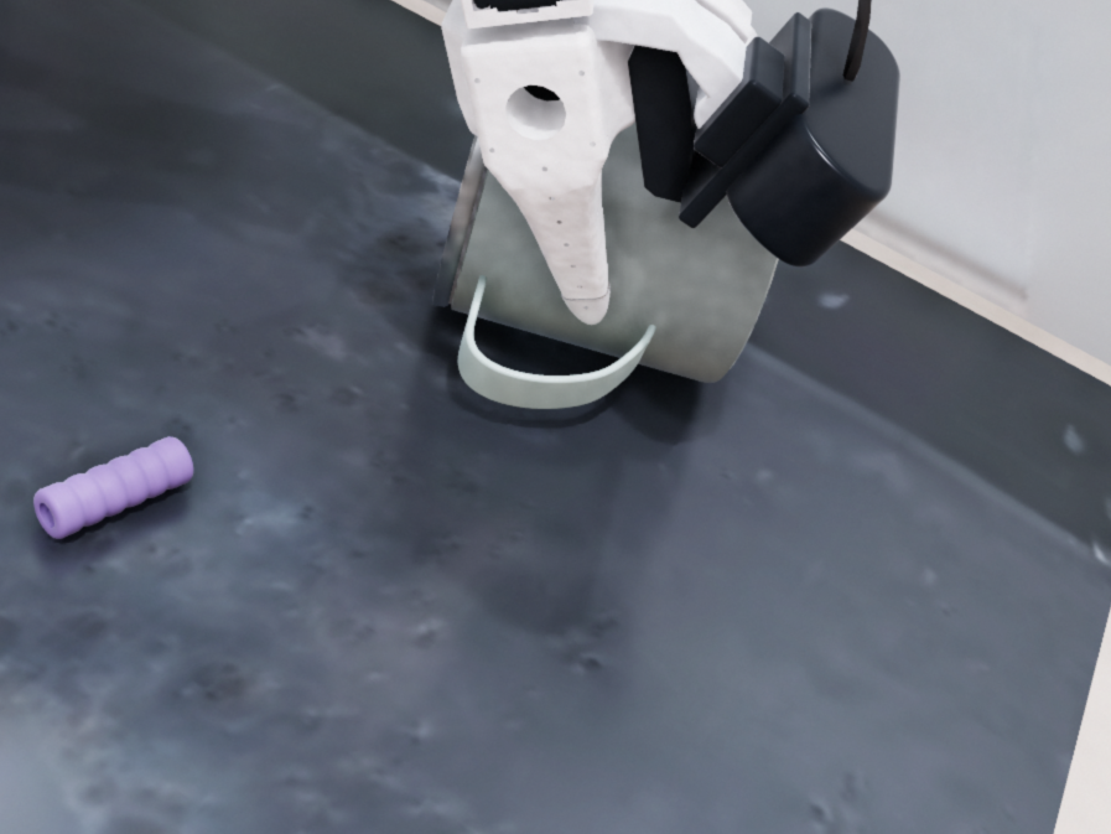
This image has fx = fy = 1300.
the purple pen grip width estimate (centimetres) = 1.2
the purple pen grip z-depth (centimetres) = 31.1
